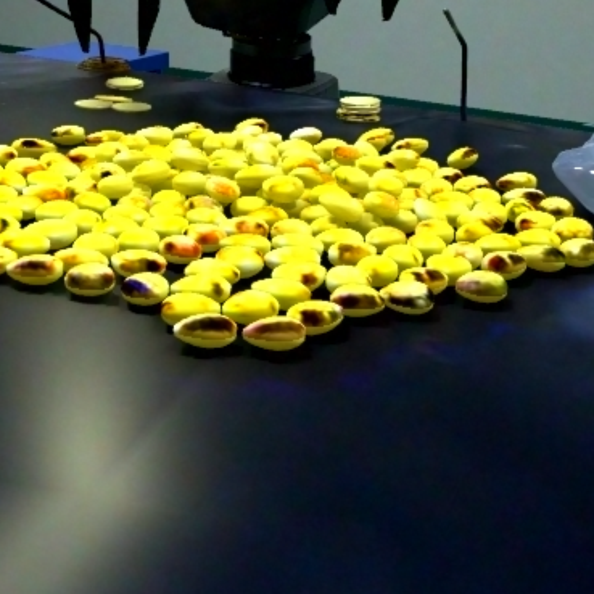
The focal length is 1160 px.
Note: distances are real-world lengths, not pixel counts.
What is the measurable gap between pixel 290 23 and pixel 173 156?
0.45 metres

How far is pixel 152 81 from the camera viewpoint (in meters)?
1.12

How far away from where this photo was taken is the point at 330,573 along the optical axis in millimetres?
363

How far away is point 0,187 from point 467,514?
1.330 ft

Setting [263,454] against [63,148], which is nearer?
[263,454]

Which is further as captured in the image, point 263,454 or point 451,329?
point 451,329

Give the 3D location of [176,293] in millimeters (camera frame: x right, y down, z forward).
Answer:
(-57, -2, 545)

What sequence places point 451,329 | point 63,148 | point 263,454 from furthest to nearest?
1. point 63,148
2. point 451,329
3. point 263,454

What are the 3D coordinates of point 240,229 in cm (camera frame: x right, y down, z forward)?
(-3.2, -3.8, 65.1)

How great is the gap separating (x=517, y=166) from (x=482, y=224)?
0.21m

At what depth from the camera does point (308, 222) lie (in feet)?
2.24

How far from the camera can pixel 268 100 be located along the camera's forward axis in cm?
105.1

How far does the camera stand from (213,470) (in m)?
0.42

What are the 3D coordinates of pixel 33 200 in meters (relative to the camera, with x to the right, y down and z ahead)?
(-0.155, -0.057, 0.679)

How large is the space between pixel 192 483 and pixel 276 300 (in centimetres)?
15.8

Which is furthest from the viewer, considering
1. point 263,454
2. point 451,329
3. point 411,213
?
point 411,213

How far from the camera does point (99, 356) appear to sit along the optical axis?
508 mm

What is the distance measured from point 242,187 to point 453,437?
0.32 metres

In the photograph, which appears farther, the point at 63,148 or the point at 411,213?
the point at 63,148

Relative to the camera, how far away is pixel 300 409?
1.536ft

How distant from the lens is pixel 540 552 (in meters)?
0.38

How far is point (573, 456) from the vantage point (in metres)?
0.44
